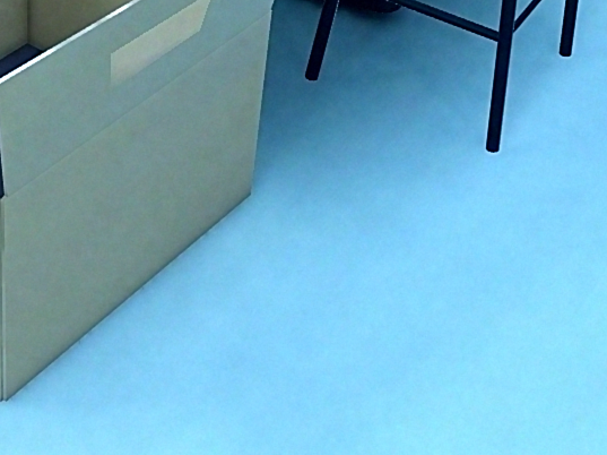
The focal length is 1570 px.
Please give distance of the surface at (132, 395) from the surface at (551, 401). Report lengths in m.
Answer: 0.47 meters or so.
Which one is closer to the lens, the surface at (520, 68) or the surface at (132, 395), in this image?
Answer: It's the surface at (132, 395).
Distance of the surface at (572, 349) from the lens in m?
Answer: The camera is 1.87 meters from the surface at (572, 349).
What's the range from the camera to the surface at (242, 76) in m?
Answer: 1.86 meters from the camera.
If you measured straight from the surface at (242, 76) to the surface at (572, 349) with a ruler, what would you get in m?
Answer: About 0.51 meters apart.
